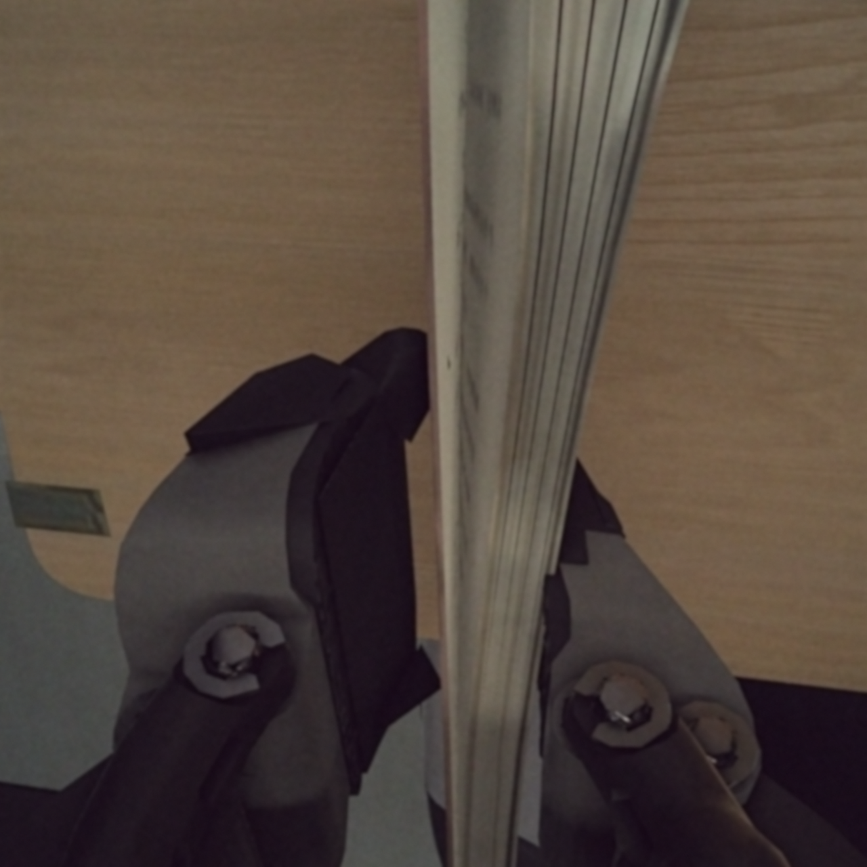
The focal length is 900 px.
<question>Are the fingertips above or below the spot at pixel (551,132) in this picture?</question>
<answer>below</answer>
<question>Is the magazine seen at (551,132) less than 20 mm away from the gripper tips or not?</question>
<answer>no</answer>
